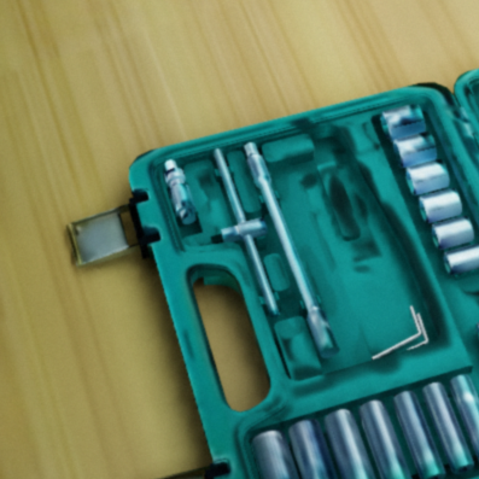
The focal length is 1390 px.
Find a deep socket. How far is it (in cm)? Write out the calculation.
Position in the image: (443, 418)
Edges: (429, 383), (465, 472)
Span in the image = √((465 − 429)² + (472 − 383)²) = 96 px
True span ≈ 4.9 cm
Depth = focal length × true span ÷ span in the image = 1390 × 4.9 ÷ 96 = 70.9 cm
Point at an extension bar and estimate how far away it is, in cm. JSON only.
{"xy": [315, 320], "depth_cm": 74.4}
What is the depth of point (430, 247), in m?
0.790
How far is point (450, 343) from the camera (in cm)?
74.6
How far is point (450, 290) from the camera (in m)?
0.775
